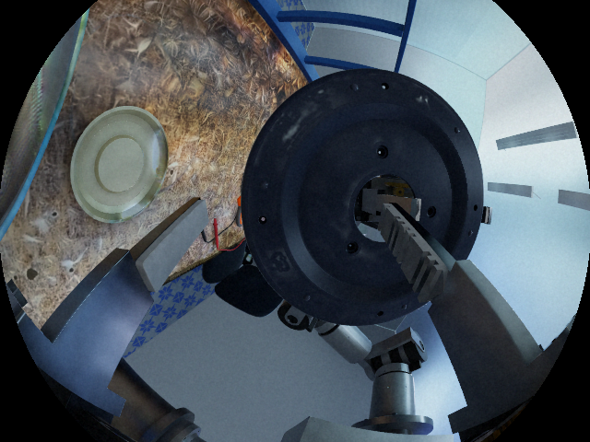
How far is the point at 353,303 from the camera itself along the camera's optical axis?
108mm

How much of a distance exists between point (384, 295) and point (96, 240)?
337 millimetres

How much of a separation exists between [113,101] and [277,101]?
449mm

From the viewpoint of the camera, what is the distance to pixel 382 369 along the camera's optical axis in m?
0.367

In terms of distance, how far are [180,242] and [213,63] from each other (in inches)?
14.04

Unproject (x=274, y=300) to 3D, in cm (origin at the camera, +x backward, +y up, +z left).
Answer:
(-148.8, -61.4, 16.0)

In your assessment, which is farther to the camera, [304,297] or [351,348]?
[351,348]

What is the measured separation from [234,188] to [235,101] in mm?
214

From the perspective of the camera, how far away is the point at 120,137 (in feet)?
0.571

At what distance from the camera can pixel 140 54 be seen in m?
0.142

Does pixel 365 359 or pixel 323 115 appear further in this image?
pixel 365 359

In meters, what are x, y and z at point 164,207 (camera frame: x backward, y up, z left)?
(-0.302, 0.023, 0.225)

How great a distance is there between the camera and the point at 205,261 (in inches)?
18.78

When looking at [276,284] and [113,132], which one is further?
[113,132]

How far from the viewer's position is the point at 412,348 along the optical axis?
14.33 inches

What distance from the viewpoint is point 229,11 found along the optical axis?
209mm

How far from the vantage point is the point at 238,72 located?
0.323m
